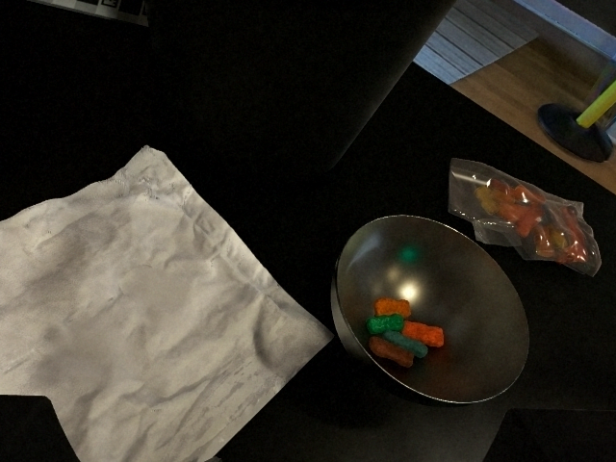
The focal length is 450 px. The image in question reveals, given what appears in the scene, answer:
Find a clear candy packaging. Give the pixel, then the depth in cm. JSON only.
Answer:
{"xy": [515, 222], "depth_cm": 39.1}

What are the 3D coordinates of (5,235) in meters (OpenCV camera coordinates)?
(-0.191, 0.003, 0.273)

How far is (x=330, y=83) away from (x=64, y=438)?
25.2 cm

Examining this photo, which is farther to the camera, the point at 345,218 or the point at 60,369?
the point at 345,218

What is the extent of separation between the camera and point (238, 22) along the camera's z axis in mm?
237

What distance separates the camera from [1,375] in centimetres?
23.0

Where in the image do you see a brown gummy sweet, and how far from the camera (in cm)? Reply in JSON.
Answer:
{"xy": [383, 351], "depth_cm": 29.5}

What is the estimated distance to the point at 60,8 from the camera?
0.43 m

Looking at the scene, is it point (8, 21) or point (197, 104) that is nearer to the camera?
point (197, 104)

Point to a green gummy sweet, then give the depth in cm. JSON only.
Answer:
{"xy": [376, 322], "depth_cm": 30.8}

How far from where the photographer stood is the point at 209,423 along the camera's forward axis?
0.796 feet

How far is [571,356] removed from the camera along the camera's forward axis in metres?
0.35

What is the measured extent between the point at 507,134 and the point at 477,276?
0.861ft

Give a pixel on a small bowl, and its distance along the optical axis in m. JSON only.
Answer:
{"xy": [452, 371], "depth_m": 0.293}

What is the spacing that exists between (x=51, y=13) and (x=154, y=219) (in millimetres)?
267

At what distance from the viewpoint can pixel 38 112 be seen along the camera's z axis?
34.5 cm

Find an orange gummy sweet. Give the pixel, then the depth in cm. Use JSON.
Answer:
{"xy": [396, 306], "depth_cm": 31.7}

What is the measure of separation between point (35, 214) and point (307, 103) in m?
0.19

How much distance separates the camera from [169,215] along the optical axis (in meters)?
0.32

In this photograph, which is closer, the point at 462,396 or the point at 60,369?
the point at 60,369

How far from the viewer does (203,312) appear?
0.28m

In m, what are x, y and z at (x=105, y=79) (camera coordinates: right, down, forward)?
(-0.179, -0.134, 0.387)
